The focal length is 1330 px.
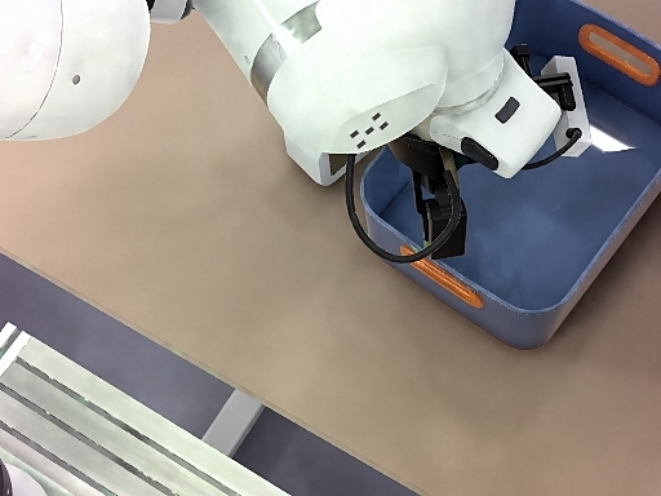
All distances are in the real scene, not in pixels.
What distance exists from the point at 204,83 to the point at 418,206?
12.30 inches

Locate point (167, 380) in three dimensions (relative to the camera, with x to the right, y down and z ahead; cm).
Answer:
(-25.7, 20.8, 209.1)

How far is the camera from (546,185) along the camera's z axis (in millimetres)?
1183

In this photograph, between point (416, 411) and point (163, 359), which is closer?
point (416, 411)

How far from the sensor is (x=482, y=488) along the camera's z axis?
1078 millimetres

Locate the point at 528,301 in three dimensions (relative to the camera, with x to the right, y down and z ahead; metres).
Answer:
(0.169, 0.046, 1.137)

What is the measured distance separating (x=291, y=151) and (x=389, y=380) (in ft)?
0.741

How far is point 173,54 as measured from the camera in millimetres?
1274

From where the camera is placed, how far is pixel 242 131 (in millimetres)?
1234

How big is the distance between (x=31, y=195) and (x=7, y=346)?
0.175 meters

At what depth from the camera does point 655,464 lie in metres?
1.081

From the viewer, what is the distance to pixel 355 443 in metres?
1.099

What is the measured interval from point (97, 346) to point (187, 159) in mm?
960

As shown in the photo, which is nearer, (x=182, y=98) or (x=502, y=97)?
(x=502, y=97)

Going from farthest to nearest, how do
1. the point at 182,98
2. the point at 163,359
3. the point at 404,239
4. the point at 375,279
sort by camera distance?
the point at 163,359, the point at 182,98, the point at 375,279, the point at 404,239

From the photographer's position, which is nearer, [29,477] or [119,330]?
[29,477]

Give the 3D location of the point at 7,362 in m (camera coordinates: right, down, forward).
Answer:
(-0.313, 0.111, 1.289)

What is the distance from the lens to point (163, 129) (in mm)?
1238

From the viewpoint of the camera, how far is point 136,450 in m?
1.247

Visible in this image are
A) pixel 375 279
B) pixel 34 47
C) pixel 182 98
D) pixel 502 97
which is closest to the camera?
pixel 34 47

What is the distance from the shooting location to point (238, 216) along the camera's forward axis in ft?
3.921

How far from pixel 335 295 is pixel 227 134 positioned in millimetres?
191

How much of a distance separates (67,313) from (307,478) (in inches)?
18.91
